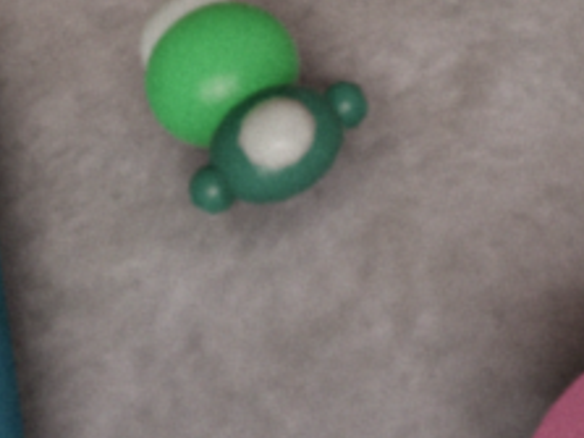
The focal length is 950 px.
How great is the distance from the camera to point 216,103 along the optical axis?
13.6cm

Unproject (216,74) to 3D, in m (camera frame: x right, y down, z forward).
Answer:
(-0.010, -0.020, 0.135)

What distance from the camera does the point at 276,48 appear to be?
0.138m

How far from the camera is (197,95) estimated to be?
0.136 metres

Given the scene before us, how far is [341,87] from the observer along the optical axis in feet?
0.439

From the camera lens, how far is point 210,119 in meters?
0.137

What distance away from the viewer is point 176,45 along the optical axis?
0.451 ft

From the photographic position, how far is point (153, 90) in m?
0.140

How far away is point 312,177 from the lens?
13.1 centimetres

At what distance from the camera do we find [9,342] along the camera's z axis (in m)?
0.136
